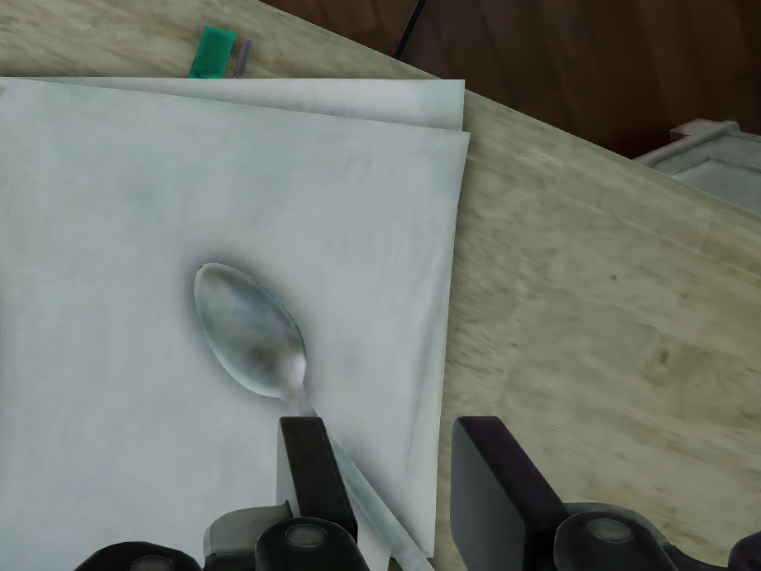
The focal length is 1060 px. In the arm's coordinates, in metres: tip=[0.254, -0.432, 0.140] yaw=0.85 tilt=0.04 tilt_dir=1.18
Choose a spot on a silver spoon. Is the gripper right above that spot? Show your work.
Silver spoon: at (244, 323)
Where the gripper would land: (264, 236)
Offset right in the picture ≈ -0.006 m
Offset up in the picture ≈ -0.028 m
Picture right, in the arm's axes = (cos(yaw), sin(yaw)) = (cos(0.85), sin(0.85)) = (0.660, 0.751)
Picture up, in the arm's axes = (-sin(yaw), cos(yaw)) = (-0.751, 0.660)
Move = offset right × picture right + offset up × picture up = -0.006 × (0.660, 0.751) + (-0.028) × (-0.751, 0.660) = (0.017, -0.023) m
New position = tip + move = (0.254, -0.432) + (0.017, -0.023) = (0.271, -0.455) m
Distance to move = √(0.017² + (-0.023)²) = 0.029 m
Lined up (within 0.02 m)? 0.029 ≥ 0.02, so no
